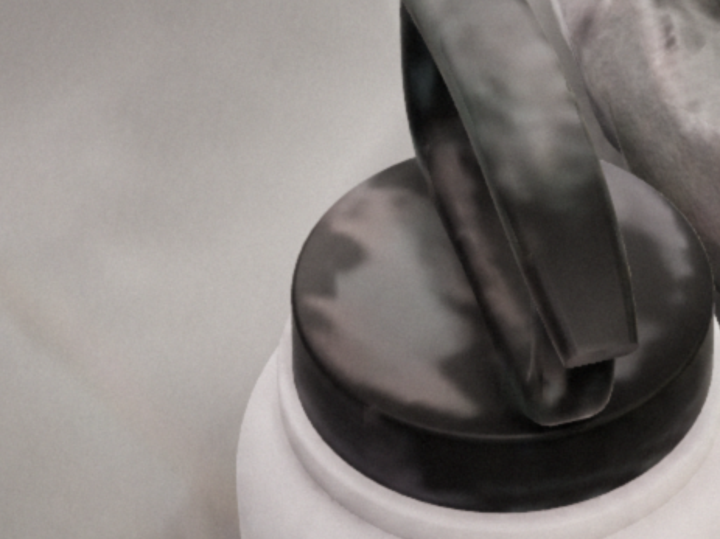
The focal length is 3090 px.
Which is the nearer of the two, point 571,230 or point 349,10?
point 571,230

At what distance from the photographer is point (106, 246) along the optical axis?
0.844m

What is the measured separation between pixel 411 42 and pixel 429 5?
0.028 meters

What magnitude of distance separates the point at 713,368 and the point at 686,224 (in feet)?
0.079

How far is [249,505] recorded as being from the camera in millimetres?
515

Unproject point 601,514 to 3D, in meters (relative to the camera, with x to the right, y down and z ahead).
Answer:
(0.038, 0.039, 0.485)

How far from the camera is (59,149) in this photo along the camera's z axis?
2.862 feet

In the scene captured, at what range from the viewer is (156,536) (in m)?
0.769

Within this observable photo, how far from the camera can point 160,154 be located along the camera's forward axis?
2.853 ft

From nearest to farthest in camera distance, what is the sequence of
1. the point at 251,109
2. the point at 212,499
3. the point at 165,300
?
the point at 212,499, the point at 165,300, the point at 251,109

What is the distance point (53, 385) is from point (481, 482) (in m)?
0.341

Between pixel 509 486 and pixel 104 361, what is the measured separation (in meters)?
0.344

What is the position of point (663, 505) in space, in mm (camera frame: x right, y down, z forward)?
(49, 38, 496)

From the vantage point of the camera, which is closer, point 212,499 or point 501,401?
point 501,401

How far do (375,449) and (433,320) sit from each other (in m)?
0.023

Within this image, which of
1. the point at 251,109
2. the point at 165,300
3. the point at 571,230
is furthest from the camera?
the point at 251,109

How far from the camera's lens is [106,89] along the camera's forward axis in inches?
35.05

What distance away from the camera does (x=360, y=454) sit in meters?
0.489

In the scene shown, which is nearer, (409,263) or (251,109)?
(409,263)

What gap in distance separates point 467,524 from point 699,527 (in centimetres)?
4.1

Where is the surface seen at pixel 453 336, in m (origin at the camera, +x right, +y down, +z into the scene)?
(0.015, 0.011, 0.487)

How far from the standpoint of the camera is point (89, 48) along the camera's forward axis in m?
0.903

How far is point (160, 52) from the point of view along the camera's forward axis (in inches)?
35.48
